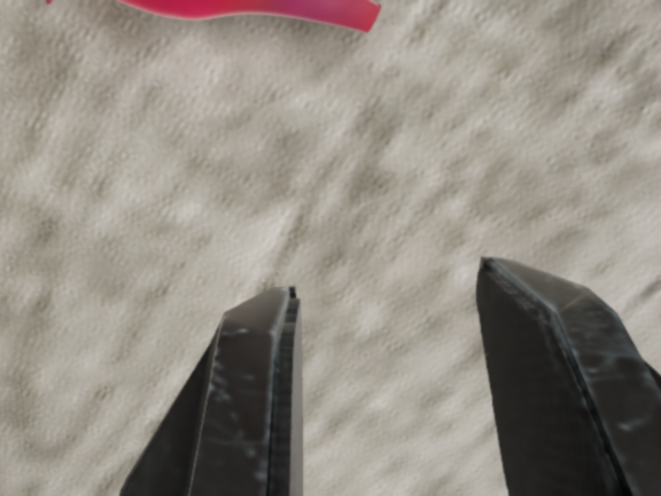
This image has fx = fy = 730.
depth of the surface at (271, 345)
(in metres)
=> Roughly 0.073 meters.
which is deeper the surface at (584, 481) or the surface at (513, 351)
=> The surface at (513, 351).
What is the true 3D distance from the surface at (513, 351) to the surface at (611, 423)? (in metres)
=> Roughly 0.023 meters.
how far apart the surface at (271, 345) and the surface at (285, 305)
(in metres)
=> Roughly 0.019 meters.
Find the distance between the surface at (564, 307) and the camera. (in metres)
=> Roughly 0.076 meters.
